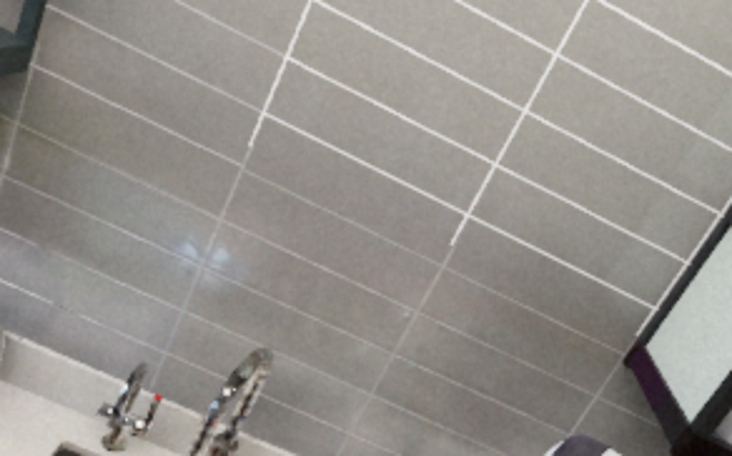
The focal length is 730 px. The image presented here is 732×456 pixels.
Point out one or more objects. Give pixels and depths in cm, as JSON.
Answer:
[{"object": "faucet", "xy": [209, 422], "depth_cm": 117.2}]

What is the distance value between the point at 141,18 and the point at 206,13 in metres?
0.110

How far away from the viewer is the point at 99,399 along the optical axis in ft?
4.837

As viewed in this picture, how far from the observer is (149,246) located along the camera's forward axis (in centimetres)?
138.5

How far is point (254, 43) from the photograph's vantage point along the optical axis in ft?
4.156

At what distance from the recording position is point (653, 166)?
1.274 metres

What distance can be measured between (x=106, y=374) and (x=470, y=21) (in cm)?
97.1

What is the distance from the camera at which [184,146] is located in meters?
1.326

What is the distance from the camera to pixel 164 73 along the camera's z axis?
1.292m

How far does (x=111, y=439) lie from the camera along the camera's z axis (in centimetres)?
142.9

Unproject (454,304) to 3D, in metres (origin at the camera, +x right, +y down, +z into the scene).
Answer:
(0.172, 0.149, 1.374)

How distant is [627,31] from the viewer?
1.216 m

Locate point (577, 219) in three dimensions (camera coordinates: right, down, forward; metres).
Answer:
(0.386, -0.012, 1.310)
